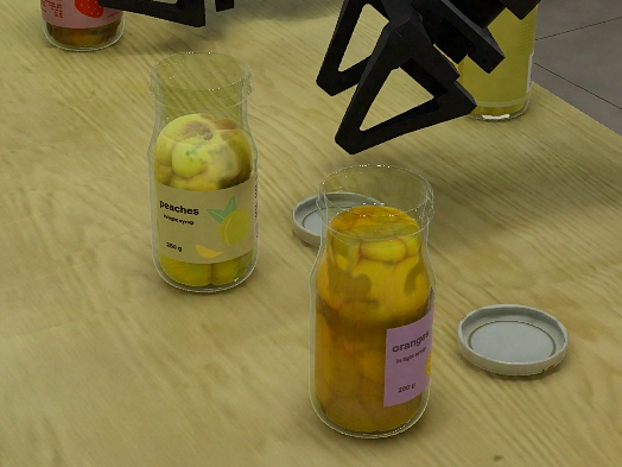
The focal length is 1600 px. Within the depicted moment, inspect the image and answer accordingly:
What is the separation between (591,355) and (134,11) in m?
0.486

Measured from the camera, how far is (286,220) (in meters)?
0.981

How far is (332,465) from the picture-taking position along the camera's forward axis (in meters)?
0.770

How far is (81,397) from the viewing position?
818 mm

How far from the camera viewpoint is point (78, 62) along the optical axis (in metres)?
1.188

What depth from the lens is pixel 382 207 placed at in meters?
0.773

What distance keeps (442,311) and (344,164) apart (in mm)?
187

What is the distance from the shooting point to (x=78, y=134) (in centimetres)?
108.2

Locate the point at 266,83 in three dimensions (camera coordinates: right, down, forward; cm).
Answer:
(-3.2, -10.8, 115.8)

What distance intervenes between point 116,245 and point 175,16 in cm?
28.6

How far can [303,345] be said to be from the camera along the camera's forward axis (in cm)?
86.1

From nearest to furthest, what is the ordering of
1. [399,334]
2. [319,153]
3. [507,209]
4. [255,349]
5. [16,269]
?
[399,334] → [255,349] → [16,269] → [507,209] → [319,153]

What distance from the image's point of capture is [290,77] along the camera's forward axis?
1.168 meters

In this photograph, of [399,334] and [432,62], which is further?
[432,62]

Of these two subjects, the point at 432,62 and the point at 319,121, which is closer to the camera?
the point at 432,62

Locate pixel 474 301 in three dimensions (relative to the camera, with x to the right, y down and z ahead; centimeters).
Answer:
(9.2, 3.8, 90.2)

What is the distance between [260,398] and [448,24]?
0.884 feet

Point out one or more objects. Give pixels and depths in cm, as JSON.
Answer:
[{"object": "orange jar", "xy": [359, 297], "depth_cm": 74.6}]
